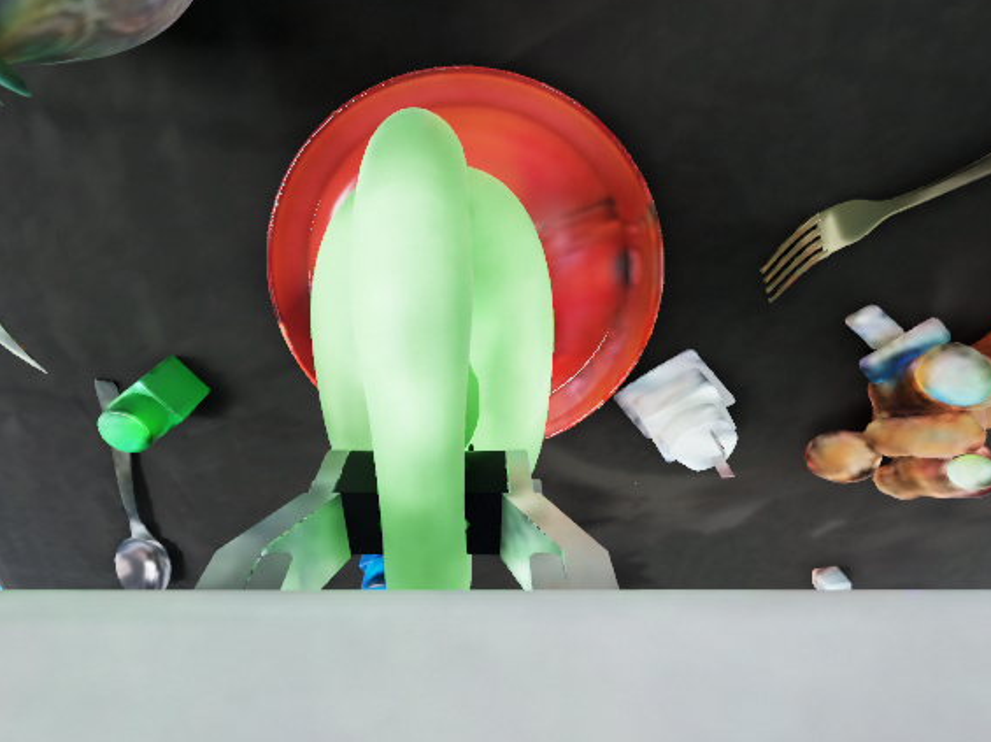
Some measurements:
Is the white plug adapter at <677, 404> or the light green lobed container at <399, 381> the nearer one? The light green lobed container.
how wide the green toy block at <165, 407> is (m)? Around 0.030 m.
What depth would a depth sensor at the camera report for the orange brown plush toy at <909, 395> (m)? Around 0.268 m.
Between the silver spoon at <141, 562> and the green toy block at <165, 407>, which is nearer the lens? The green toy block.
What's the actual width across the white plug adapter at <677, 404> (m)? Around 0.063 m.
